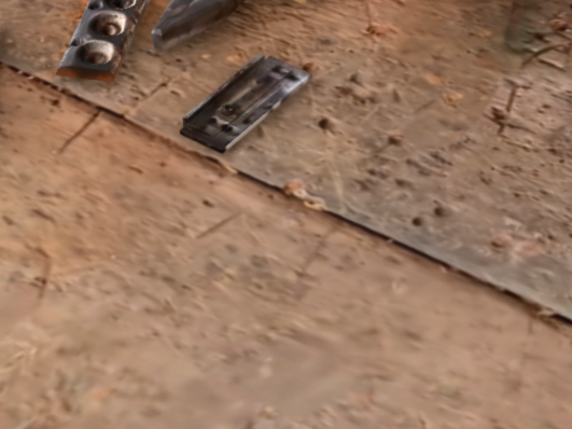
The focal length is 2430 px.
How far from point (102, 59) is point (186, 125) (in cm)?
8.0

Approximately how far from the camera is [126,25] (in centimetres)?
143.4

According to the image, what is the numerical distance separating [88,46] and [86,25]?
0.78 inches

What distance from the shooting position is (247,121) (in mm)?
1371

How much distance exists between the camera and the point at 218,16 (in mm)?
1436

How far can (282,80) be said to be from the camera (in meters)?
1.398

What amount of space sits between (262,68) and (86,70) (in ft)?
0.333

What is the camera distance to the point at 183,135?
1366 mm

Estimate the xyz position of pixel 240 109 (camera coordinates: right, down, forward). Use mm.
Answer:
(-26, -60, 1377)

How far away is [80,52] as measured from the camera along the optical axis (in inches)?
55.74

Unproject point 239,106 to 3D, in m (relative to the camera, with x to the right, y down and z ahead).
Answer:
(-0.026, -0.062, 1.380)

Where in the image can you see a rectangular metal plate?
[212,128]

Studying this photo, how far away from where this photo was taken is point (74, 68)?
140.5 cm

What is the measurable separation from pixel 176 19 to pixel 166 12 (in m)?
0.010

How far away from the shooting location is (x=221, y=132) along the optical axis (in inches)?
53.70
